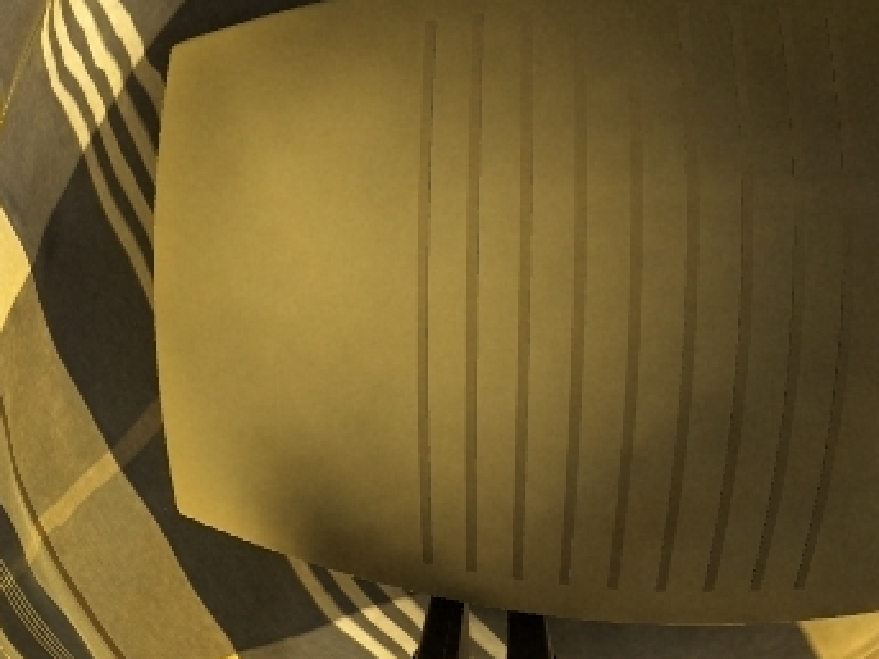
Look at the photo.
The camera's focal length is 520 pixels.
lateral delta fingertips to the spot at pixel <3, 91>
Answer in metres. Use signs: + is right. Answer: -0.216
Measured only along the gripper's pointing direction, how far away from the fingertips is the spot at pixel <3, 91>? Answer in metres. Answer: 0.052
